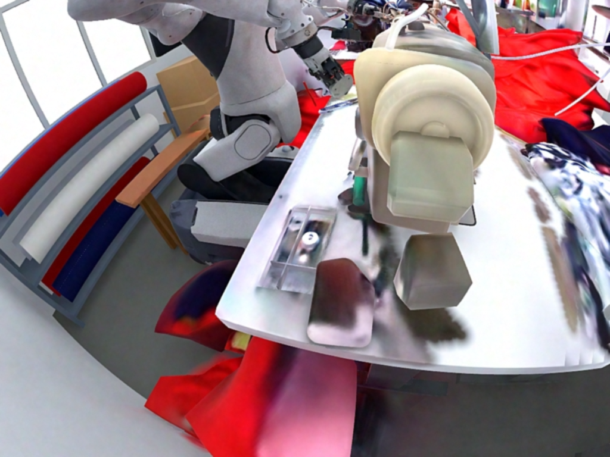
Farther one, the metal lever @ 361,145 or the wooden bench @ 146,199? Answer in JSON. Answer: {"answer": "wooden bench"}
Which is the closer of the two, the spot at pixel 353,302 or the cream disc @ 430,103? Answer in JSON. Answer: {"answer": "cream disc @ 430,103"}
I need to know: is the spot at pixel 217,38 over 210 millimetres from the camera? Answer in JSON. Answer: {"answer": true}
